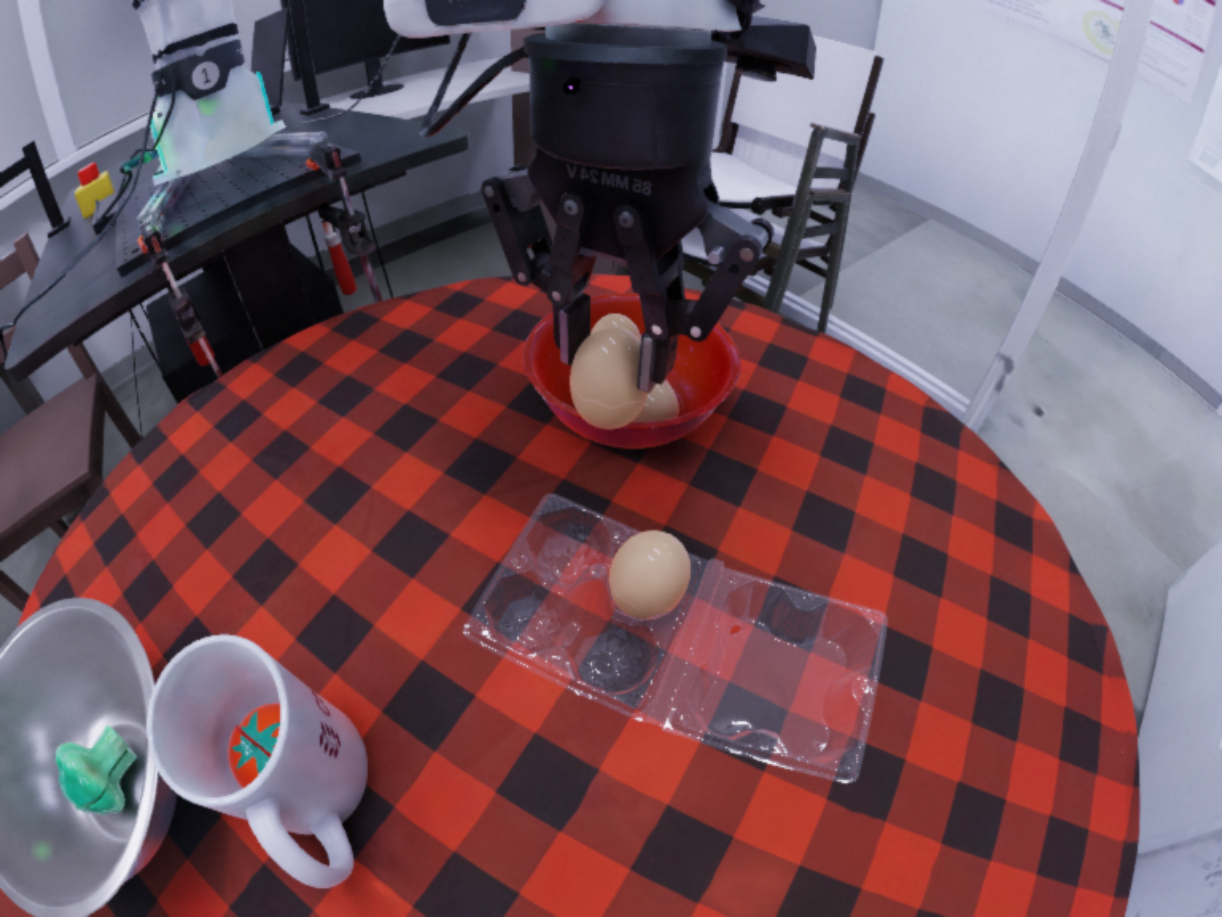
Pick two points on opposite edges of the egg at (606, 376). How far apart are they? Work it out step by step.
Physical span ≈ 5.5 cm
Opposite edges: (601, 329), (613, 427)
Apparent span = √((613 − 601)² + (427 − 329)²) = 99 px
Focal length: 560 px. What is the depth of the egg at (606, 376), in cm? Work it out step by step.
Distance = focal length × physical span / apparent span = 560 × 5.5 / 99 = 31.1 cm
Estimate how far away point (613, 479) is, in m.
0.40
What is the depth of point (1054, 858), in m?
0.20
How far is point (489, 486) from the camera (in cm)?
39.2
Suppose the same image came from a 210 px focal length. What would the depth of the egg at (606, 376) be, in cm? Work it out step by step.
Distance = focal length × physical span / apparent span = 210 × 5.5 / 99 = 11.7 cm
